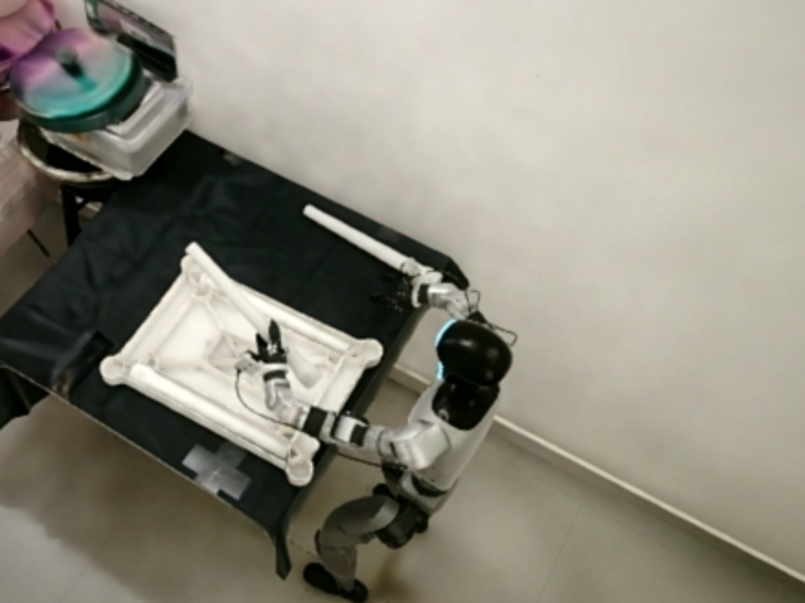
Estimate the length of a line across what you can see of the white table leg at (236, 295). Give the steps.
Physical span ≈ 26.4 cm
Edge pixels: (190, 244), (268, 331)
Span in pixels = √((268 − 190)² + (331 − 244)²) = 117 px
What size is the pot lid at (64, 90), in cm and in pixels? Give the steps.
Physical span ≈ 33.4 cm
Edge pixels: (28, 121), (122, 44)
Span in pixels = √((122 − 28)² + (121 − 44)²) = 122 px
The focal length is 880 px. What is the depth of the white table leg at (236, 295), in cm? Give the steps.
Distance = focal length × physical span ÷ span in pixels = 880 × 26.4 ÷ 117 = 198.6 cm
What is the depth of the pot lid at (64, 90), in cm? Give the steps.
Distance = focal length × physical span ÷ span in pixels = 880 × 33.4 ÷ 122 = 240.9 cm
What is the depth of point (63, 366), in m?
2.221
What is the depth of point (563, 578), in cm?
268.9
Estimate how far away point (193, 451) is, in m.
2.097
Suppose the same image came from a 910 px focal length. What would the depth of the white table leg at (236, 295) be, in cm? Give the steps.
Distance = focal length × physical span ÷ span in pixels = 910 × 26.4 ÷ 117 = 205.3 cm
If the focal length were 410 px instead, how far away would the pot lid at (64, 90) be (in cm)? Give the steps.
Distance = focal length × physical span ÷ span in pixels = 410 × 33.4 ÷ 122 = 112.2 cm
